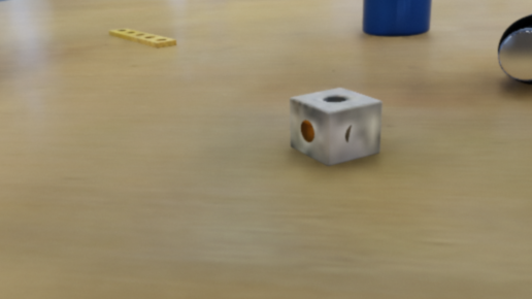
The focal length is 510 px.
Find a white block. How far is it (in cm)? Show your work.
Location: (347, 119)
Endpoints: (289, 126), (381, 126)
Span in pixels = 381 − 289 = 92 px
Actual span ≈ 4.1 cm
Depth = focal length × actual span / span in pixels = 510 × 4.1 / 92 = 22.7 cm
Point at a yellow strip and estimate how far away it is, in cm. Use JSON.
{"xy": [135, 38], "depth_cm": 59.6}
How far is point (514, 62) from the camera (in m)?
0.306
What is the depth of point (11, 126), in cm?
31.2
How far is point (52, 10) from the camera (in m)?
1.087
